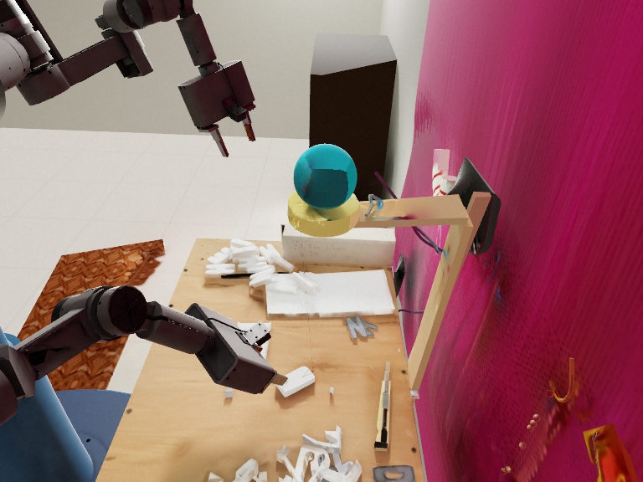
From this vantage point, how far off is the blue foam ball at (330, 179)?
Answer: 58.5 cm.
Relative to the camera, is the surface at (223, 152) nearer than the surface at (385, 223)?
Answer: Nope.
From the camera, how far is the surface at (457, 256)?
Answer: 67.4 cm.
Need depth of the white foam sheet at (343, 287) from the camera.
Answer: 104.3 cm.
